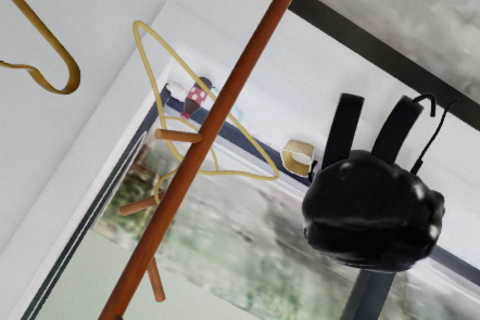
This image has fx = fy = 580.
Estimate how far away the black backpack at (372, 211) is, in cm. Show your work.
Real size ≈ 41.5 cm
Opposite edges: (365, 270), (383, 123)
Size in the image = √((383 − 365)² + (270 − 123)²) = 148 px
Depth = focal length × real size ÷ size in the image = 580 × 41.5 ÷ 148 = 162.6 cm
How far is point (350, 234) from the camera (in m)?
1.54
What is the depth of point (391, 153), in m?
1.62
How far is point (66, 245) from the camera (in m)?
1.62
